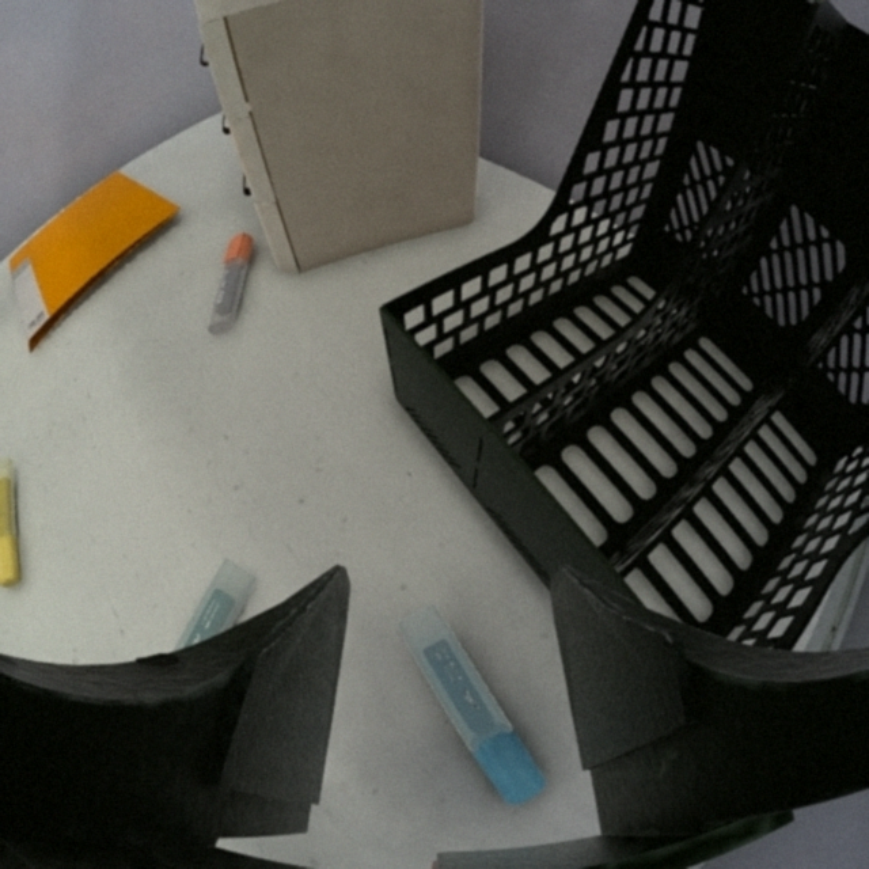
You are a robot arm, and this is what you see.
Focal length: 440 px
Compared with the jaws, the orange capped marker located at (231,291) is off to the left.
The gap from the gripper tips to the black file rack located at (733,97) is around 326 mm.
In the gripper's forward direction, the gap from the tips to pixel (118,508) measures 93 mm.
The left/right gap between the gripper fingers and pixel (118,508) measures 236 mm to the left.
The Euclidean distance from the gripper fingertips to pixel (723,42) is 341 mm.
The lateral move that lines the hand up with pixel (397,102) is 31 mm to the left.
